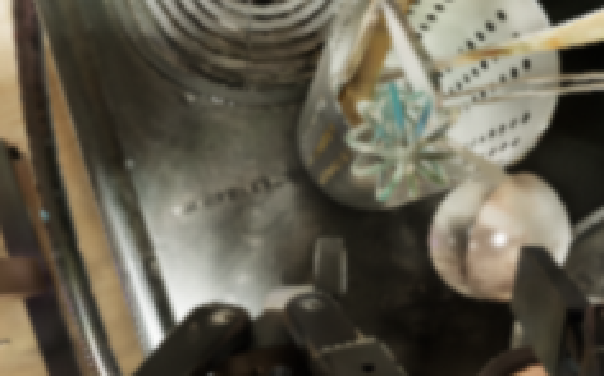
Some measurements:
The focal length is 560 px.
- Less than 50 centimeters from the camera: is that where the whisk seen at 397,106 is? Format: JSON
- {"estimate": true}
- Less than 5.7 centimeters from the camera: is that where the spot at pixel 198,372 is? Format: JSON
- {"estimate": false}
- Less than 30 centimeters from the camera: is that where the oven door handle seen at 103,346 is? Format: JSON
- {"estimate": false}
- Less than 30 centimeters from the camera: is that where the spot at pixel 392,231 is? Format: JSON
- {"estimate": false}
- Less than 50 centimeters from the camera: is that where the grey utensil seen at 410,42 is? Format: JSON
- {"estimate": true}
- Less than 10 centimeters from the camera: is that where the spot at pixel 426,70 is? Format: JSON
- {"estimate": false}
